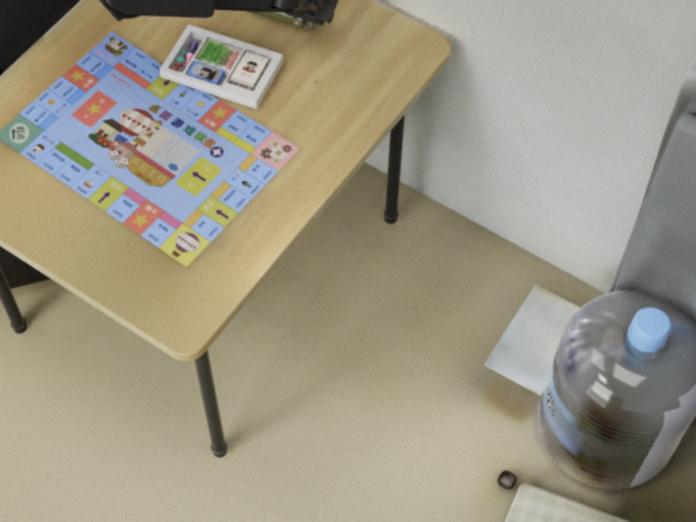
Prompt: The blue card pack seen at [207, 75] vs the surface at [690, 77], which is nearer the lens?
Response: surface at [690, 77]

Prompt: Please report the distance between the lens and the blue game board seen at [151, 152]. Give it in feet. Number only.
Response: 7

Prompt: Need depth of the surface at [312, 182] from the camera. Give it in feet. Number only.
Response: 7

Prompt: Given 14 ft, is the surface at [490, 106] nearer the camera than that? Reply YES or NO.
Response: YES

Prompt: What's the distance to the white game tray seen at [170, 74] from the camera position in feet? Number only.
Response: 7

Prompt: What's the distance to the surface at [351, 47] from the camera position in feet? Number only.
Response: 7

